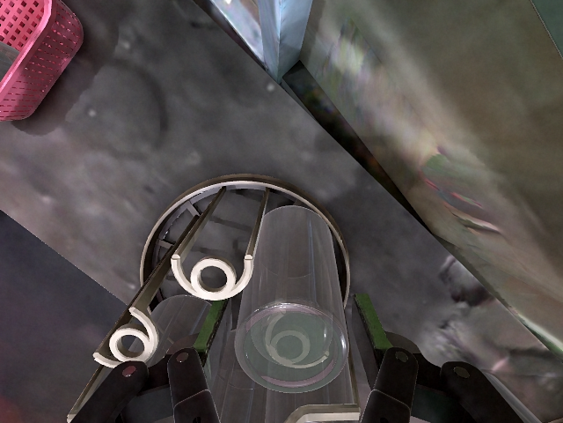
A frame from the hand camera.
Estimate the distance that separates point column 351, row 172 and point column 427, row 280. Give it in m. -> Roughly 0.149 metres.
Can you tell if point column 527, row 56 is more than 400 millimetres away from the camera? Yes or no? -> No.
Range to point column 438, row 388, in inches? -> Roughly 3.5 inches.
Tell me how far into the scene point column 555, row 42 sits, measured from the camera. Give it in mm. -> Roughly 107 millimetres.
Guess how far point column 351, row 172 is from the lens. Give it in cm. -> Roughly 24.7 centimetres.
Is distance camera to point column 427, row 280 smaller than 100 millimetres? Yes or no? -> No.
